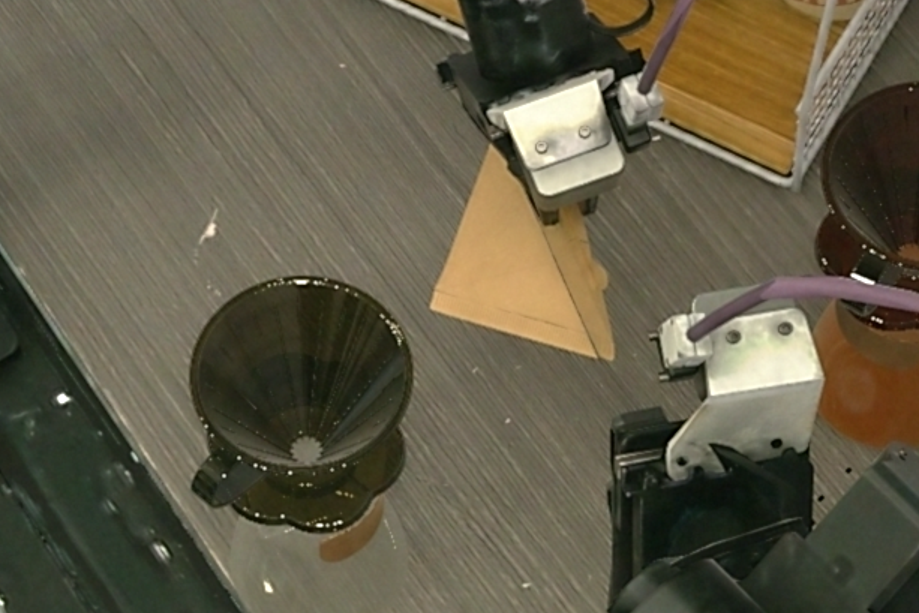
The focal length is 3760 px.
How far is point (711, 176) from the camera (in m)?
2.055
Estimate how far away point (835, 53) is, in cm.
199.1
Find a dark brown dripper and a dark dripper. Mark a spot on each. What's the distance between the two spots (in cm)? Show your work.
Dark brown dripper: at (898, 185), depth ≈ 186.6 cm
Dark dripper: at (335, 376), depth ≈ 182.0 cm
Gap across the image ≈ 29.6 cm
Depth gap = 186.6 - 182.0 = 4.6 cm
Straight-line distance = √(gap across the image² + depth gap²) = √(29.6² + 4.6²) = 30.0 cm
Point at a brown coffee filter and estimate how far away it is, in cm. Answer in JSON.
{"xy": [526, 302], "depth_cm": 186.9}
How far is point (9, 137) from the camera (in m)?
2.084
